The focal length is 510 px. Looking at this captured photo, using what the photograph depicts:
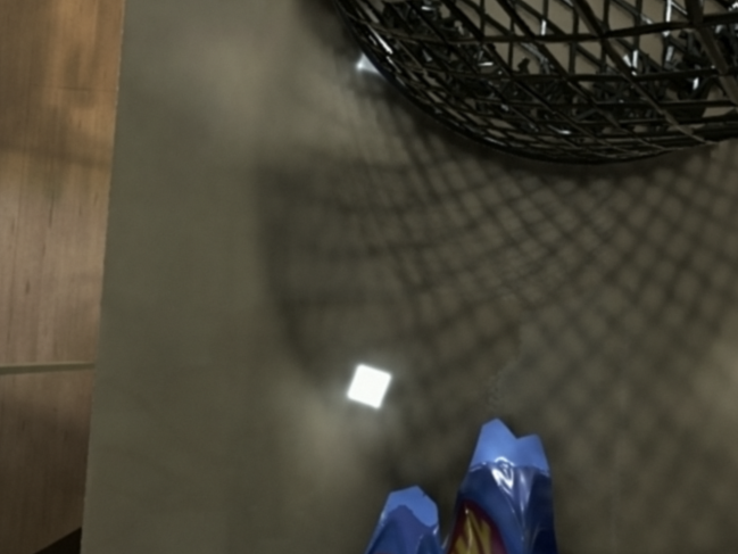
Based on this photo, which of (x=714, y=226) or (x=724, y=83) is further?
(x=714, y=226)

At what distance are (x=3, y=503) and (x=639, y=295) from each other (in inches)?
51.30

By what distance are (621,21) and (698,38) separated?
0.105 meters

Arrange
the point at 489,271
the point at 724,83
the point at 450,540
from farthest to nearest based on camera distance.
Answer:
the point at 489,271, the point at 450,540, the point at 724,83

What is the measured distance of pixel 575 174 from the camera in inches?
4.85

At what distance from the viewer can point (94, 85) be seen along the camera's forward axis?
1142 millimetres

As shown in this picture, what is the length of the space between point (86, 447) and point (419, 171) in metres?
1.149

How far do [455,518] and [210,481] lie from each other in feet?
0.194

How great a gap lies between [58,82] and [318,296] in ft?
4.098

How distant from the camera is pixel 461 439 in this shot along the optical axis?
11.8 centimetres

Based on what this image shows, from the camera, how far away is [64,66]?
3.782 feet

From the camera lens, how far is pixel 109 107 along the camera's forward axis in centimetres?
113.4

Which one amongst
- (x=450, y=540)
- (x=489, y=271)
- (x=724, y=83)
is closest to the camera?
(x=724, y=83)

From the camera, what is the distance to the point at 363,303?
12.4 centimetres

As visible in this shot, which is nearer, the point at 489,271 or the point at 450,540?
the point at 450,540

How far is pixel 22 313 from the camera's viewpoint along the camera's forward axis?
1096 millimetres

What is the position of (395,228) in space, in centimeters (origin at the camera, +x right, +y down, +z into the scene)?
(0.7, -1.0, 12.5)

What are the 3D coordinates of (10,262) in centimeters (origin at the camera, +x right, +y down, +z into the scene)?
(-70.9, -1.6, 111.1)

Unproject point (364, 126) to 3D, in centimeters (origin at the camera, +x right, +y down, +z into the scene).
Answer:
(0.0, -3.5, 12.9)

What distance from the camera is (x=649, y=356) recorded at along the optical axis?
116 millimetres

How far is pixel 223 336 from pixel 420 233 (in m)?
0.053

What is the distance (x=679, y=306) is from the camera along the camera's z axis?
11.7 centimetres

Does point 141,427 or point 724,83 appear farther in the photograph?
point 141,427
